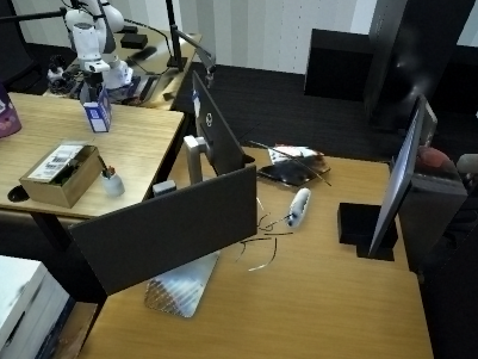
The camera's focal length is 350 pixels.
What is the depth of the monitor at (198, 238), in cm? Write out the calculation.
Real size ~ 52.7 cm
Edges: (102, 285), (257, 210)
Size in the image = sqrt((257 - 102)**2 + (285 - 210)**2) = 172 px
Distance = focal length * real size / size in the image = 350 * 52.7 / 172 = 107.2 cm
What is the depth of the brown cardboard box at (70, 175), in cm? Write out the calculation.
Real size ~ 19.8 cm
Edges: (47, 152), (85, 190)
Size in the image = sqrt((85 - 47)**2 + (190 - 152)**2) = 54 px
Distance = focal length * real size / size in the image = 350 * 19.8 / 54 = 128.3 cm
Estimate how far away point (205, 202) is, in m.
1.044
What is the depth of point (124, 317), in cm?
112.1
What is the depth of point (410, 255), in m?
1.923
